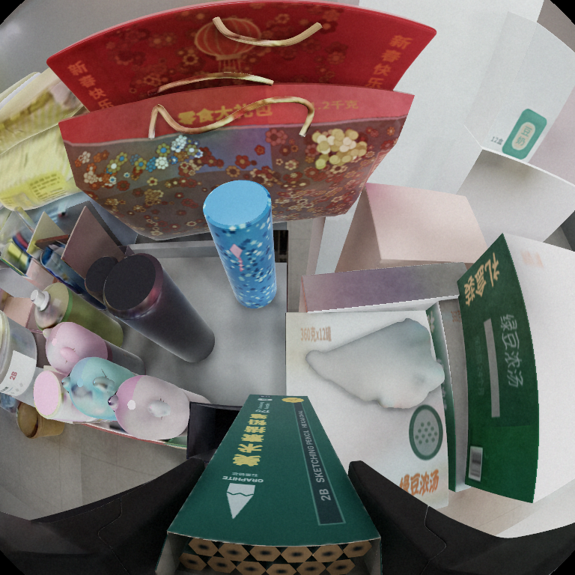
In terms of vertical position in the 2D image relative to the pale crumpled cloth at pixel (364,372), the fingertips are further down.
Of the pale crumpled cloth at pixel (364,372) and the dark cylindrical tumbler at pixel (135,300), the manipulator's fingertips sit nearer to the dark cylindrical tumbler.
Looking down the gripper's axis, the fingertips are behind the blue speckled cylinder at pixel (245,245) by 17.5cm.
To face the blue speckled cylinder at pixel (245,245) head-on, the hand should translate 3.3cm to the left and 10.0cm up.
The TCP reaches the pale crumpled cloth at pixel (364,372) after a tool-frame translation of 9.1cm to the right, 3.4cm down and 20.4cm forward.
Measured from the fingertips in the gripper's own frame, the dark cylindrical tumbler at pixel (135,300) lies 11.5cm to the left, 5.1cm up and 11.6cm forward.
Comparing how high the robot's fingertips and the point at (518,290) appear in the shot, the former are lower.
